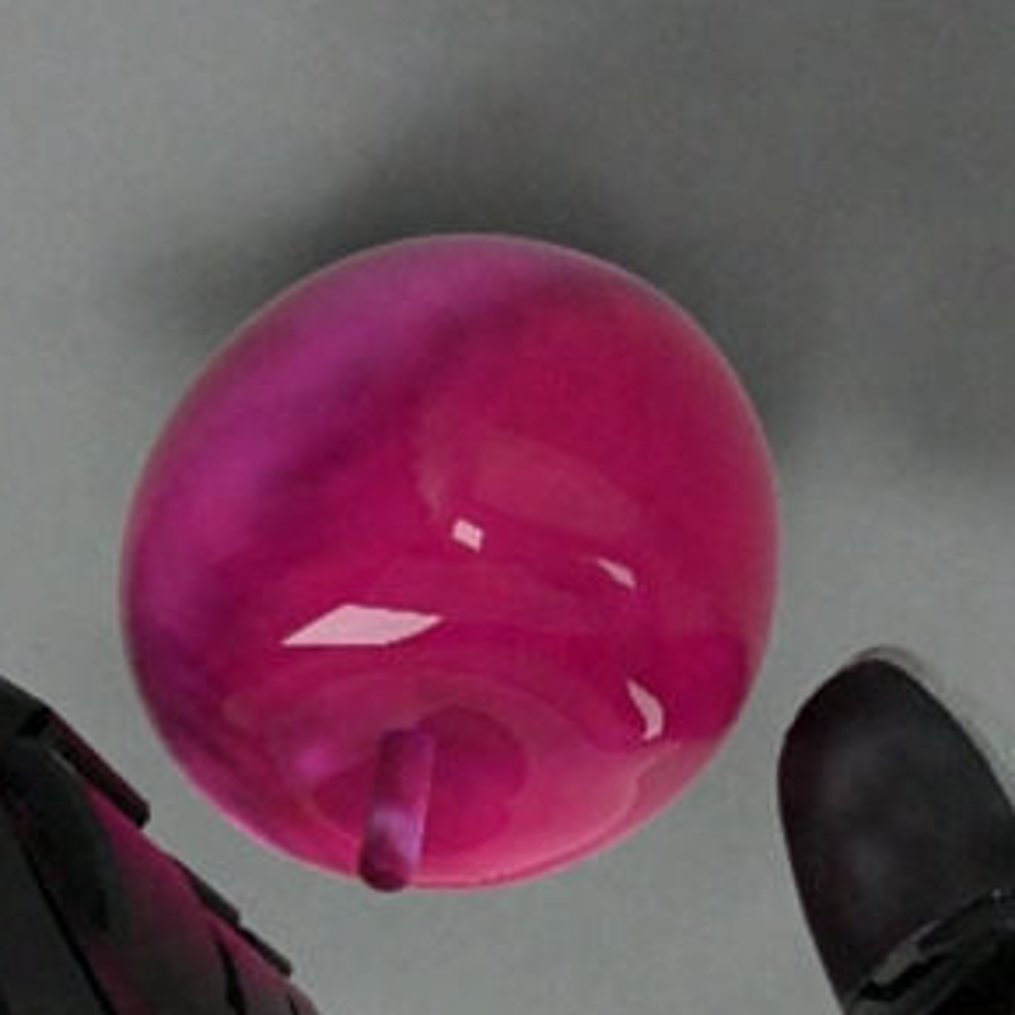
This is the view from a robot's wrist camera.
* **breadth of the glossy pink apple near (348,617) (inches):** 2.8
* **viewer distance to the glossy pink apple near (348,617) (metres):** 0.107
